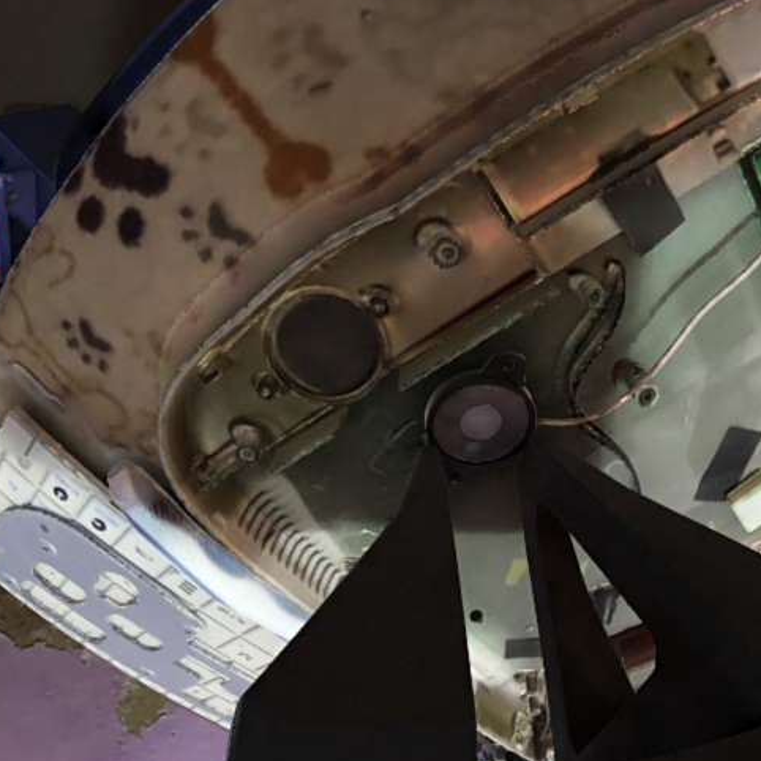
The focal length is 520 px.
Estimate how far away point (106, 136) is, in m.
0.086
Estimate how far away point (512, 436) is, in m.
0.104
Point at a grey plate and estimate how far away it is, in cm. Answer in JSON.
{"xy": [56, 540], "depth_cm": 13.8}
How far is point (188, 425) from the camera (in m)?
0.112
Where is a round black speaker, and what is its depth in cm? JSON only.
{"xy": [457, 417], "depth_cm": 10.3}
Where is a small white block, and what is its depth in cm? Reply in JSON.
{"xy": [758, 499], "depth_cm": 11.1}
